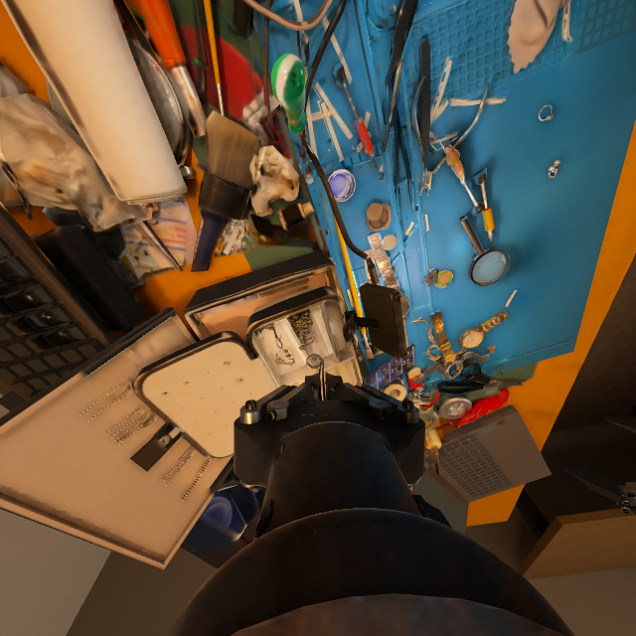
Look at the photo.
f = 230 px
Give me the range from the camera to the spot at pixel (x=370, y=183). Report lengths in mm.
It's 262 millimeters away.
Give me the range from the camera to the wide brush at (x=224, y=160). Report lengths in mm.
It's 218 millimeters away.
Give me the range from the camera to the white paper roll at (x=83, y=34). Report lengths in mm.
It's 154 millimeters away.
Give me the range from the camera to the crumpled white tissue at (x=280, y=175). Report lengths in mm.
It's 237 millimeters away.
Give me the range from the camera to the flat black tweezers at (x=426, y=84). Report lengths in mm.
It's 218 millimeters away.
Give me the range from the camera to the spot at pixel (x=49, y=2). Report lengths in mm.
It's 143 millimeters away.
